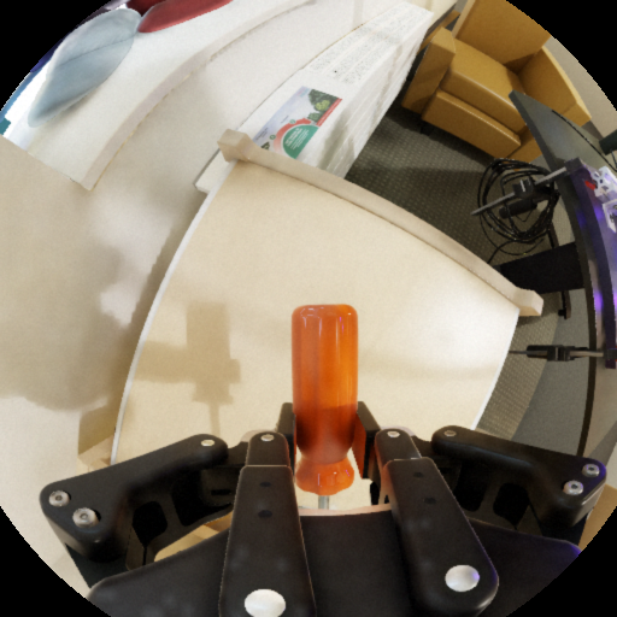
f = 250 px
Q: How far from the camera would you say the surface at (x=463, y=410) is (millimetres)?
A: Estimated at 209 mm.
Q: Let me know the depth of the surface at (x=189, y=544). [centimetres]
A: Roughly 15.7 cm from the viewpoint.
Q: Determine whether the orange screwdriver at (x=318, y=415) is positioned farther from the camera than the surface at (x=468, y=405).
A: No
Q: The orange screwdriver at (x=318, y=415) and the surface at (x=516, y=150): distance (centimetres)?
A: Just about 140.3 cm.
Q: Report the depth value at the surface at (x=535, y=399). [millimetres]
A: Approximately 925 mm.
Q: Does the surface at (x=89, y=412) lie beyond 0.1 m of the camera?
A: Yes
